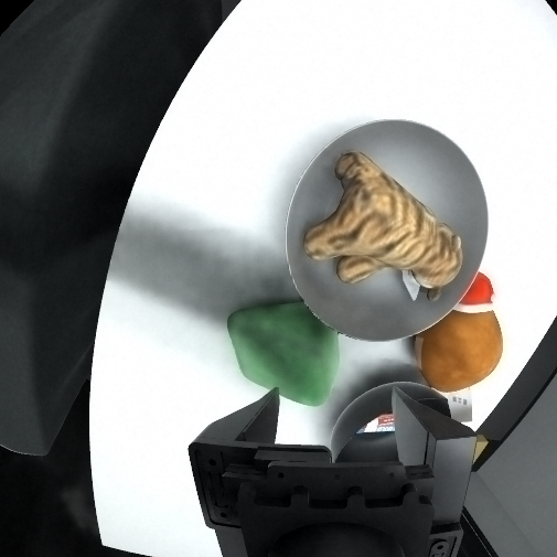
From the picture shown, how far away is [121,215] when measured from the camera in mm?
362

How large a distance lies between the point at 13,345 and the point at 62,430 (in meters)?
0.911

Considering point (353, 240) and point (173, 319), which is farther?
point (173, 319)

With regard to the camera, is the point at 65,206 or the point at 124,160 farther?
the point at 124,160

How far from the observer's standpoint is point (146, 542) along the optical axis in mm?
399

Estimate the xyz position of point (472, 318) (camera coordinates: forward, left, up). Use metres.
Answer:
(0.238, -0.179, -0.033)

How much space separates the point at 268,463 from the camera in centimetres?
9.8

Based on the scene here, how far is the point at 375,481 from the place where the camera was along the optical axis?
0.280 feet

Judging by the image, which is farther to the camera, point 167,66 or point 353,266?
point 167,66

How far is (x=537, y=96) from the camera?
23.3 centimetres

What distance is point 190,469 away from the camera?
340mm

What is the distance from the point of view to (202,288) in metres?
0.269

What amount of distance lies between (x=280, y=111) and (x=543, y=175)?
1.093ft

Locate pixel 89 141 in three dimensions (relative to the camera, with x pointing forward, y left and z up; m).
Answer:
(0.212, 0.165, 0.120)

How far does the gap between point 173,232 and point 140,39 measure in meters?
0.181

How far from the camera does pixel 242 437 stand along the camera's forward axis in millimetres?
120

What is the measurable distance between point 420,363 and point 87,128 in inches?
15.01
